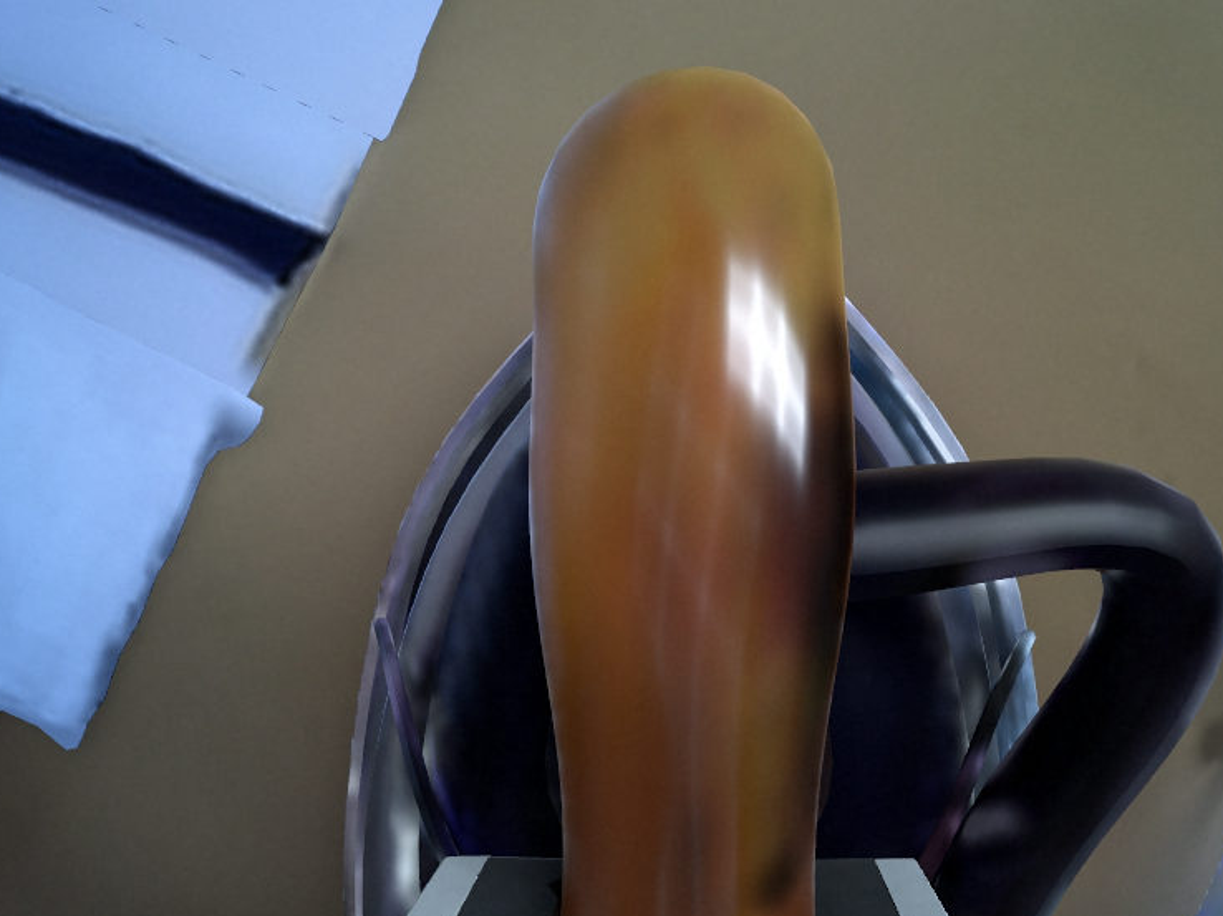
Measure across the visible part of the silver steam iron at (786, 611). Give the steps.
True span ≈ 14.1 cm
Edge pixels: (429, 464), (1159, 766)
Span in the image = √((1159 - 429)² + (766 - 464)²) = 790 px
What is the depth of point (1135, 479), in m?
0.09
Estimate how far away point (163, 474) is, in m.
0.21
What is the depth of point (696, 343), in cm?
6.0
